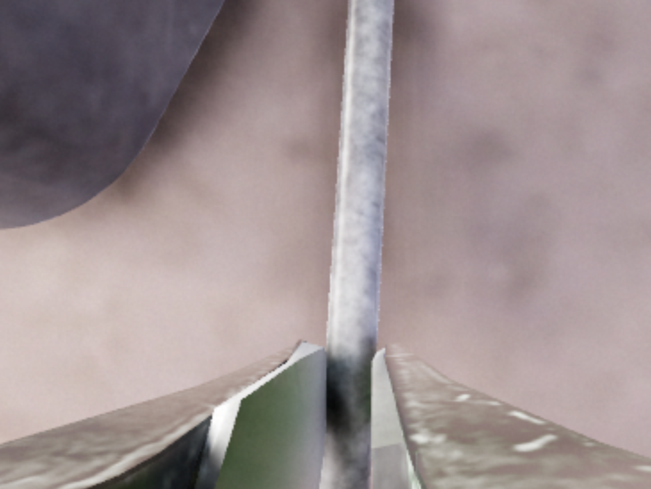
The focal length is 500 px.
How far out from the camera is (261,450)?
4.6cm

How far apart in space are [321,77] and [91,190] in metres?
0.059

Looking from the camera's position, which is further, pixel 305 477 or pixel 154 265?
pixel 154 265

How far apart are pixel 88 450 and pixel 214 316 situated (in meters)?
0.094

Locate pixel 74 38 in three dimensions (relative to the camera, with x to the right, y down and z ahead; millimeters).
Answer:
(-40, -33, 86)

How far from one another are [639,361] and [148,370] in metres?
0.122

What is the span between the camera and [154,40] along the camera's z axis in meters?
0.101

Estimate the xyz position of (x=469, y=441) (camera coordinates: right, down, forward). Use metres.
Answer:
(0.009, 0.013, 0.030)

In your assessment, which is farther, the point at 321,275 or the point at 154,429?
the point at 321,275

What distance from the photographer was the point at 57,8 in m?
0.081

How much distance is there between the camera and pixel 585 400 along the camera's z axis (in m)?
0.115

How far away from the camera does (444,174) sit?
0.121m

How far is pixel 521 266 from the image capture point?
4.65 inches

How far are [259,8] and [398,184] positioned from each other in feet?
0.183

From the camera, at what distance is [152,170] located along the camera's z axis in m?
0.130

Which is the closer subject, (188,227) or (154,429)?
(154,429)

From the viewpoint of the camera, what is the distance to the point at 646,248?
114 mm
